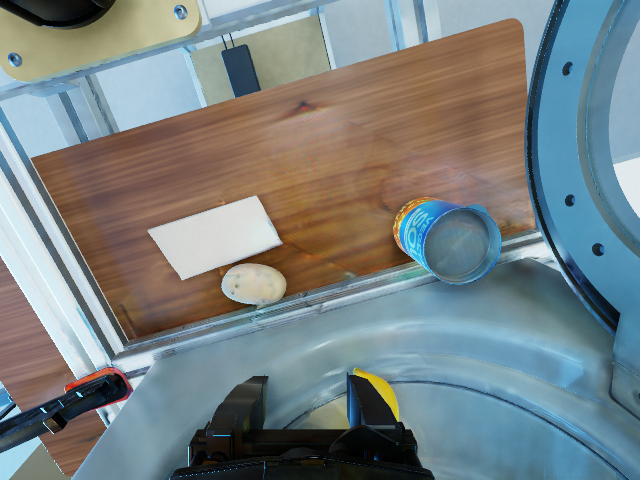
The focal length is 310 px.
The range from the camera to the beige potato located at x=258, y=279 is 11.8in.
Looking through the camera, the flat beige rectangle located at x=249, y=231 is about 12.3in away.
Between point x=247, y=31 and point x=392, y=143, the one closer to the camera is point x=392, y=143.
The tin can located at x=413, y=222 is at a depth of 10.9in.
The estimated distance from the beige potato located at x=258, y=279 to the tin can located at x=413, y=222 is 6.0in.
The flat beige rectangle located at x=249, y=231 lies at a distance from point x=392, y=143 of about 6.5in.
